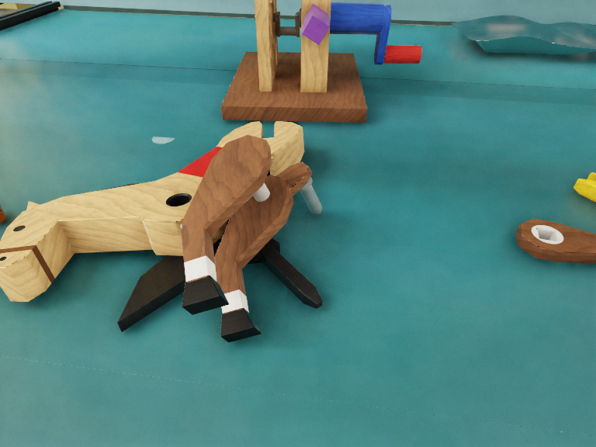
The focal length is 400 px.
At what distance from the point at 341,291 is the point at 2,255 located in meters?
0.147

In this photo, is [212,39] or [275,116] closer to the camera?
[275,116]

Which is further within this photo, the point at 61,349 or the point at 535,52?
the point at 535,52

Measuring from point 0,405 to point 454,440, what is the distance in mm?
161

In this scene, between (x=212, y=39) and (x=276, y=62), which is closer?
(x=276, y=62)

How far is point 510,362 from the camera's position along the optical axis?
15.7 centimetres

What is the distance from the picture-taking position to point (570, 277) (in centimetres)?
19.2

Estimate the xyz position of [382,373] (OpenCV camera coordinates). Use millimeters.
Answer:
(33, 58, 153)

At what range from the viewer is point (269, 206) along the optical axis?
191 millimetres

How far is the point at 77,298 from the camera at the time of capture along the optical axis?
0.181 m

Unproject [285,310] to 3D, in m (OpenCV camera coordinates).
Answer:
(-0.005, 0.038, 0.177)

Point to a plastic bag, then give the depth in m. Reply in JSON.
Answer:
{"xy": [509, 27], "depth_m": 0.481}

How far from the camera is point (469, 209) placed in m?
0.234

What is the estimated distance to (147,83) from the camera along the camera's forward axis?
390mm

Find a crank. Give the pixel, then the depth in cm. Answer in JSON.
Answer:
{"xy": [362, 24], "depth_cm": 33.0}

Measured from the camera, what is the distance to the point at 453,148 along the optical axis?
29.1 cm

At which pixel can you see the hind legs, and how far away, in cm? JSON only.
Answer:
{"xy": [261, 195], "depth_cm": 19.2}

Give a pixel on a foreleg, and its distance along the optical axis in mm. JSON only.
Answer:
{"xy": [566, 240], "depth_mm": 202}

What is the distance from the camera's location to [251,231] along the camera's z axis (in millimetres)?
186

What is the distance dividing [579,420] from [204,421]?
13.2 cm

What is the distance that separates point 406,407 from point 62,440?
0.119m
